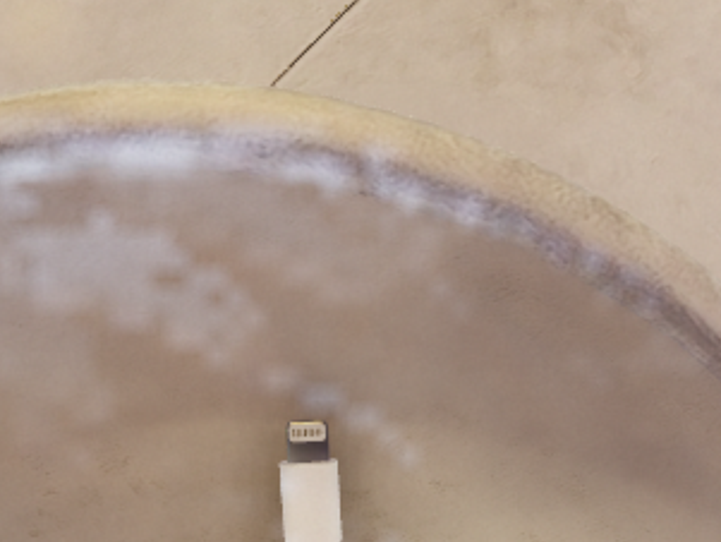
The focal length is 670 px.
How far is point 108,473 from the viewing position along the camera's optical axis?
0.11 metres

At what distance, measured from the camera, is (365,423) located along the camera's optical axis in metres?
0.11

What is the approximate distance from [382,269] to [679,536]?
0.06 meters

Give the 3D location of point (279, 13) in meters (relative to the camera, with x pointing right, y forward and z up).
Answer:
(-0.019, 0.146, 0.059)

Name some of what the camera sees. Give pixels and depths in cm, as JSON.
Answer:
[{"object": "white adapter cable", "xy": [312, 526], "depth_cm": 9.9}]

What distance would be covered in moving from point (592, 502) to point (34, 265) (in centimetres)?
8.6

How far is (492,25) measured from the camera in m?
0.15

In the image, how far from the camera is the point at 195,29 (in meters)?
0.14

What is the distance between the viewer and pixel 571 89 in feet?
0.50

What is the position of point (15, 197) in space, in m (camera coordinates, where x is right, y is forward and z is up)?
(-0.035, 0.061, 0.007)

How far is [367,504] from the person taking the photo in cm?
11.5

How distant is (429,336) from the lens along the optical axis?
0.287ft

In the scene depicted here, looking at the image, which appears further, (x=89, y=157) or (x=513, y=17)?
(x=513, y=17)

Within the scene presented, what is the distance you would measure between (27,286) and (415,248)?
49 mm

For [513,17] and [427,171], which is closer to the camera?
[427,171]

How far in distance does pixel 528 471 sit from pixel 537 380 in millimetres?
22

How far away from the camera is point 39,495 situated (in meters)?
0.11
